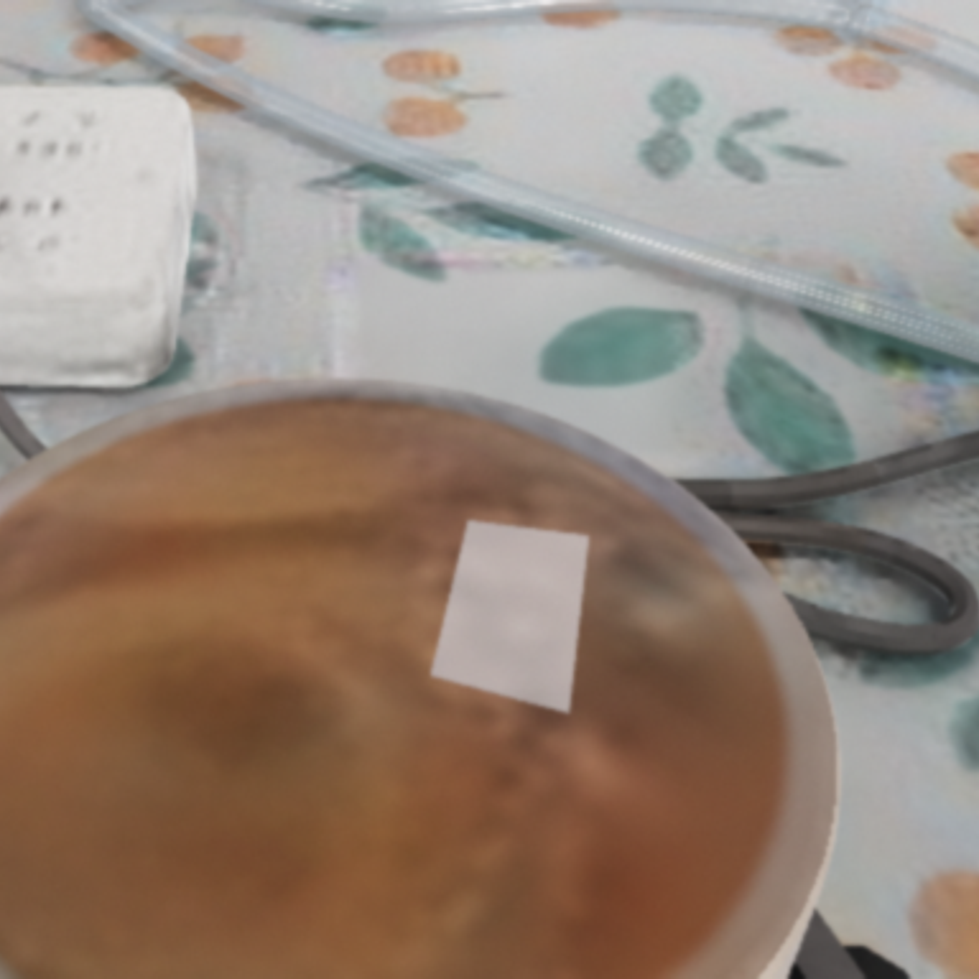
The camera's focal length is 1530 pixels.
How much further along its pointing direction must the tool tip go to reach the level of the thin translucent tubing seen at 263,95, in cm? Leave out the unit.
28.9

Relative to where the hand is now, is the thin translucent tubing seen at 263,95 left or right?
left

